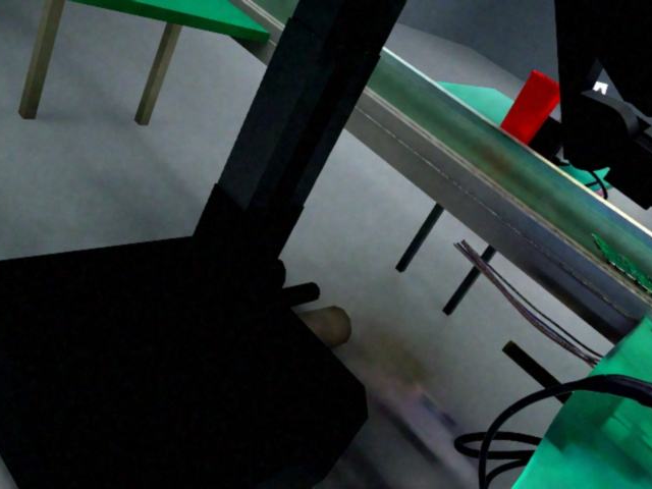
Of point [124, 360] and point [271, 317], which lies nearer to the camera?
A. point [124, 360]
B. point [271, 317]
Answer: A.
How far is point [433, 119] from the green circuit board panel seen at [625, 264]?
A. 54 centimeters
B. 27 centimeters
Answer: A.
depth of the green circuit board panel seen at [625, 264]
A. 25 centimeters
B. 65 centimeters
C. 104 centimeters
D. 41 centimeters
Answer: C.
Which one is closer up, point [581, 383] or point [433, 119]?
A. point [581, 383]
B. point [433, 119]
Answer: A.
